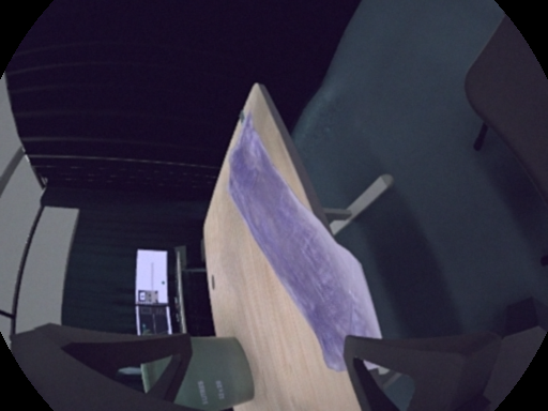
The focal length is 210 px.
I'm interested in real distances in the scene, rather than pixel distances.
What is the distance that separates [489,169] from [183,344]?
2.601ft

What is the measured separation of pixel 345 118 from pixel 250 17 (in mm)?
750

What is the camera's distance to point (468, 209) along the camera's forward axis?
1.496ft

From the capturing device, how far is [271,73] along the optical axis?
1.059m

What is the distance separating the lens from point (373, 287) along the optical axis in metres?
0.778

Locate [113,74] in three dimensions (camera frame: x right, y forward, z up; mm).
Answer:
(-900, 753, 738)

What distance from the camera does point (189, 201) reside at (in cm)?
180.7

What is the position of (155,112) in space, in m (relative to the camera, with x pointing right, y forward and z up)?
(-0.724, 1.041, 0.567)

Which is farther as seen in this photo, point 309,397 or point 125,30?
point 125,30

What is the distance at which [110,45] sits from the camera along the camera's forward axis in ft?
2.008

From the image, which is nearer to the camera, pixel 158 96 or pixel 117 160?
pixel 158 96

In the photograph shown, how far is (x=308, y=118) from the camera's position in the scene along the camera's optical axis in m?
1.284

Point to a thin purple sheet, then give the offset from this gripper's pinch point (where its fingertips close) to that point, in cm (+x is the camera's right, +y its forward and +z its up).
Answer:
(298, 265), offset (2.6, 9.7, 1.9)

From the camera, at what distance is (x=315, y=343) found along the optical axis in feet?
0.562

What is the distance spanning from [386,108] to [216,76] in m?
0.924

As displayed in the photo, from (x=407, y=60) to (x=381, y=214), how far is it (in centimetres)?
70.5

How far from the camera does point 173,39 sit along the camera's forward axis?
71.9 centimetres

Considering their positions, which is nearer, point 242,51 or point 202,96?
point 242,51
